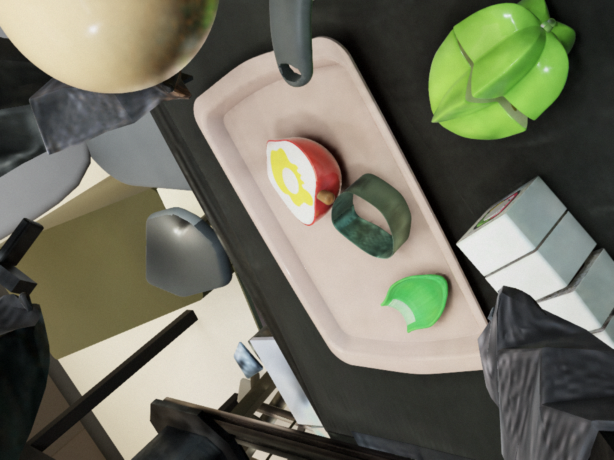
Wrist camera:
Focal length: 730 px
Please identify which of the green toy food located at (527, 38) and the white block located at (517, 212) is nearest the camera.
The green toy food, by the look of it.
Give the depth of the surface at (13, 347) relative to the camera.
It's 9 centimeters away.
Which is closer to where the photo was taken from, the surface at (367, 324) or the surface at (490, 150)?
That's the surface at (490, 150).
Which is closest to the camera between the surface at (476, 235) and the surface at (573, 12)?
The surface at (573, 12).
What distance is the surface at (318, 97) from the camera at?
The surface at (318, 97) sits about 41 centimeters away.
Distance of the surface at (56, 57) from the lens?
I'd estimate 12 centimeters.
